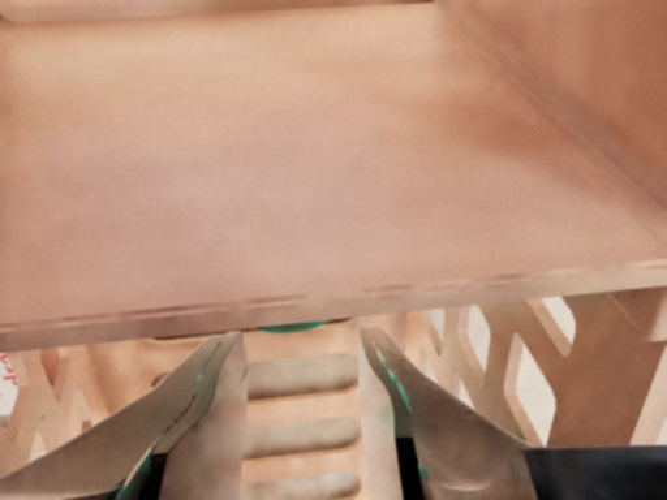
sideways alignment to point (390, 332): 2.3 centimetres to the right.
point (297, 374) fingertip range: 4.6 centimetres.
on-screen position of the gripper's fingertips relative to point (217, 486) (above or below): Above.
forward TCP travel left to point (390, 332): 1.2 centimetres.
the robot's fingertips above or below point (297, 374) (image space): Above.
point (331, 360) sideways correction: 0.8 centimetres to the right.
